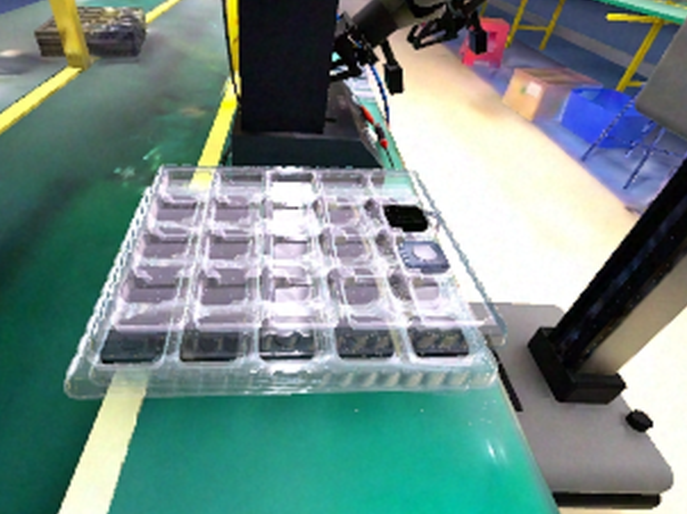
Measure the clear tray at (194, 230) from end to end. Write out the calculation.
Physical size ≈ 31.8 cm
Opposite edges: (120, 261), (468, 258)
Size in pixels = √((468 − 120)² + (261 − 258)²) = 348 px
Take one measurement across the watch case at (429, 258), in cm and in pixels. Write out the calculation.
Physical size ≈ 4.4 cm
Opposite edges: (403, 258), (448, 258)
Size in pixels = 448 − 403 = 45 px
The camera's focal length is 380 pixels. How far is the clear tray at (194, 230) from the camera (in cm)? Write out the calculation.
Depth = focal length × physical size ÷ size in pixels = 380 × 31.8 ÷ 348 = 34.7 cm
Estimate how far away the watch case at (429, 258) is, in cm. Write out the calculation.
Depth = focal length × physical size ÷ size in pixels = 380 × 4.4 ÷ 45 = 37.2 cm
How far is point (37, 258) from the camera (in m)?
0.472
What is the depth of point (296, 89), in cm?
52.1
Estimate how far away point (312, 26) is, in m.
0.472
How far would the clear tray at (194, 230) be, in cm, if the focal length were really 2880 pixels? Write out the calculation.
Depth = focal length × physical size ÷ size in pixels = 2880 × 31.8 ÷ 348 = 263.2 cm
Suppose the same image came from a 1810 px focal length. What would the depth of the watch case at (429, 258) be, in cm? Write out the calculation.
Depth = focal length × physical size ÷ size in pixels = 1810 × 4.4 ÷ 45 = 177.0 cm
